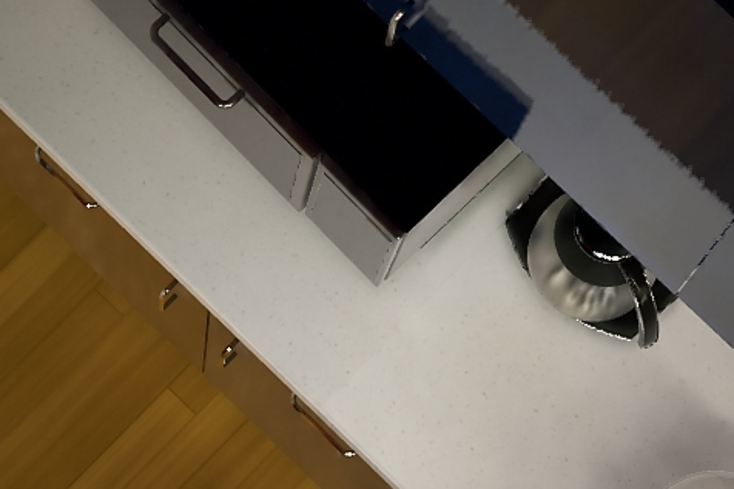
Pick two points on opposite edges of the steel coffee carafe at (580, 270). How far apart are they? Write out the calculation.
Physical size ≈ 19.4 cm
Opposite edges: (535, 227), (656, 341)
Size in the image = √((656 − 535)² + (341 − 227)²) = 166 px
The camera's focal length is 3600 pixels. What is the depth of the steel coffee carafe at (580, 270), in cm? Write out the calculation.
Distance from the camera = focal length × physical size ÷ size in the image = 3600 × 19.4 ÷ 166 = 420.7 cm
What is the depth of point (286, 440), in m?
4.843
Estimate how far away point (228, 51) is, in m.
3.969
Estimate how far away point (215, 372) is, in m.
4.867
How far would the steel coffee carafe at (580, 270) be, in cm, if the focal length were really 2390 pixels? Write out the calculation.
Distance from the camera = focal length × physical size ÷ size in the image = 2390 × 19.4 ÷ 166 = 279.3 cm
